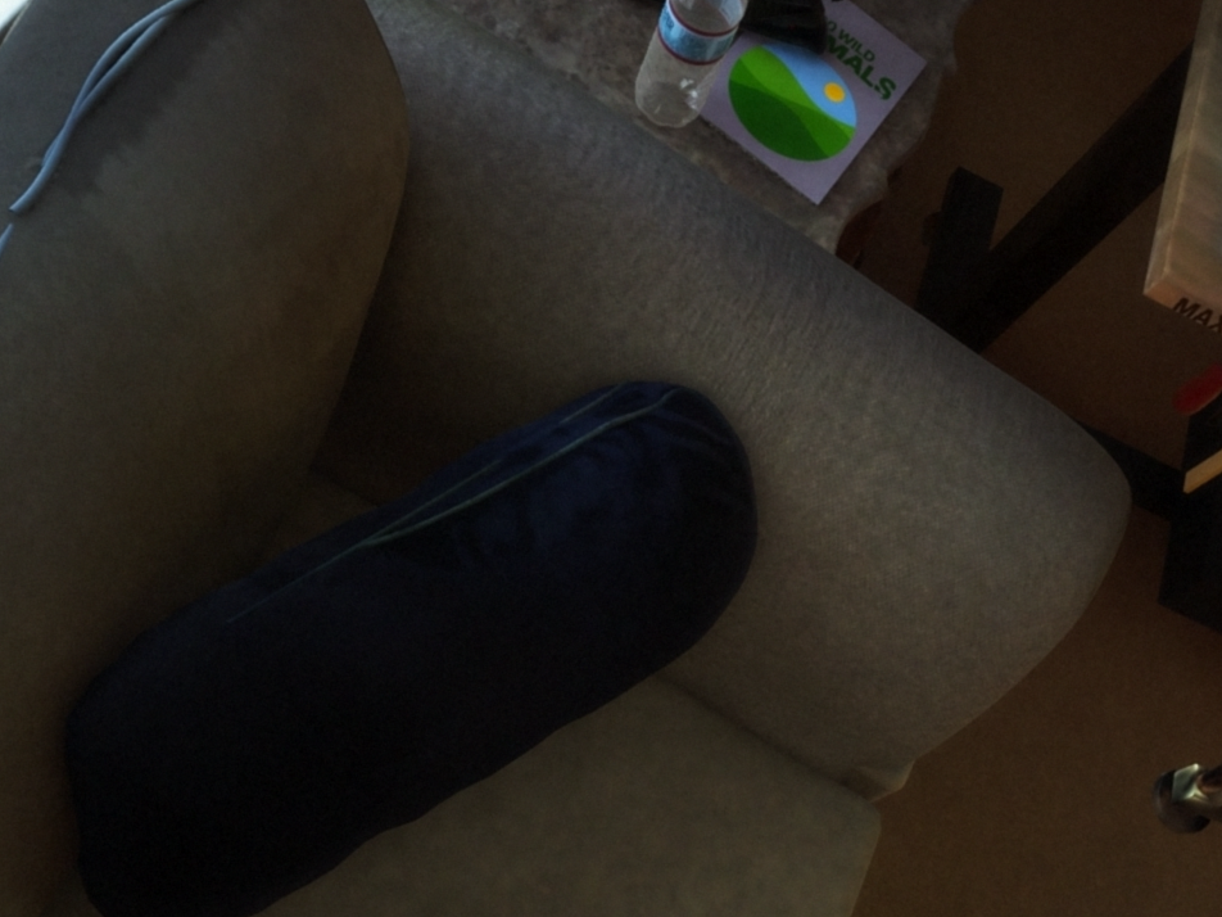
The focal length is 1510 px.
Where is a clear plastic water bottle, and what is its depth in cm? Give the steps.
Location: (689, 26)
Edge pixels: (650, 39), (720, 66)
Size in pixels = √((720 - 650)² + (66 - 39)²) = 75 px
Real size ≈ 6.3 cm
Depth = focal length × real size / size in pixels = 1510 × 6.3 / 75 = 126.8 cm
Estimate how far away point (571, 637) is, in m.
1.01
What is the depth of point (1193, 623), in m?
2.07
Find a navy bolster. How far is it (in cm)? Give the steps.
Location: (646, 500)
Edge pixels: (79, 840), (748, 456)
Size in pixels = √((748 - 79)² + (840 - 456)²) = 771 px
Real size ≈ 51.0 cm
Depth = focal length × real size / size in pixels = 1510 × 51.0 / 771 = 99.9 cm
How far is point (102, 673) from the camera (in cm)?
92.3
